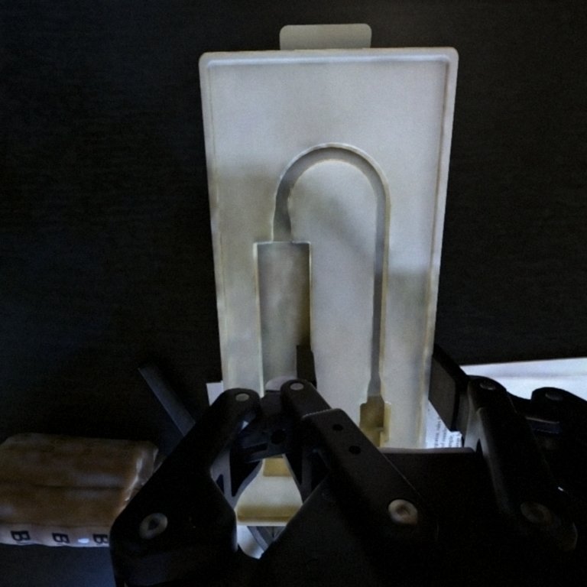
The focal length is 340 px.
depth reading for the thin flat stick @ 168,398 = 0.19 metres
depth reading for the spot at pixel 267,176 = 0.13 metres
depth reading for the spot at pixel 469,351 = 0.19 metres
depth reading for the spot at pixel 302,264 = 0.15 metres
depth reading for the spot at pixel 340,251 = 0.14 metres
